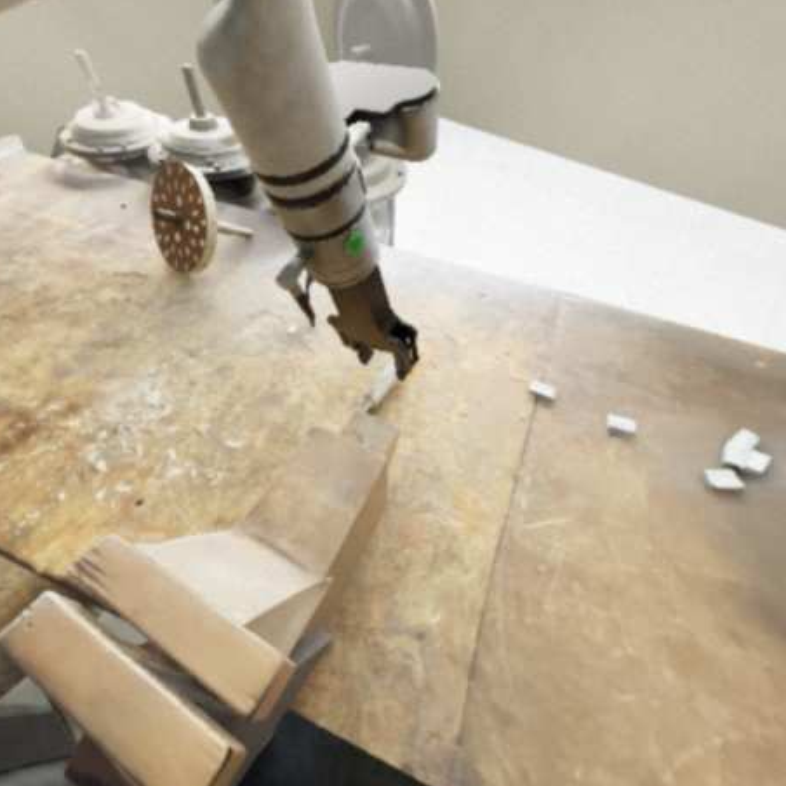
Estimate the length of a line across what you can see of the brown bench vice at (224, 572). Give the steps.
Real size ≈ 16.6 cm
Endpoints: (160, 650), (338, 435)
Size in the image = √((338 − 160)² + (650 − 435)²) = 279 px
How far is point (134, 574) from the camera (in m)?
0.176
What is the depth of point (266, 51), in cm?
15.5
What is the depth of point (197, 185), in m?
0.462
